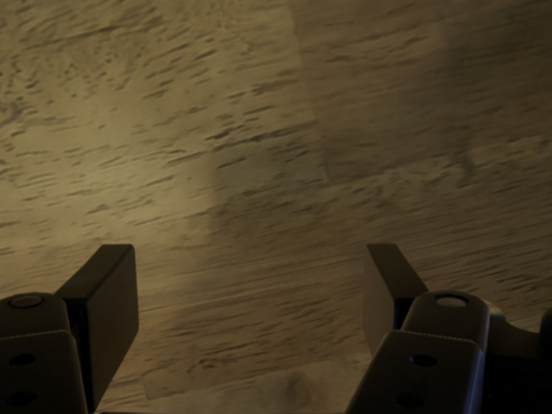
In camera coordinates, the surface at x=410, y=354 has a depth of 7.2 centimetres.
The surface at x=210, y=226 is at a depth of 22.3 centimetres.
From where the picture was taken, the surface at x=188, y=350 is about 23.1 centimetres away.
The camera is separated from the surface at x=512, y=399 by 9.6 centimetres.
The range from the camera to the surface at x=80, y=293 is 11.0 centimetres.
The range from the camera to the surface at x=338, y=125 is 21.6 centimetres.
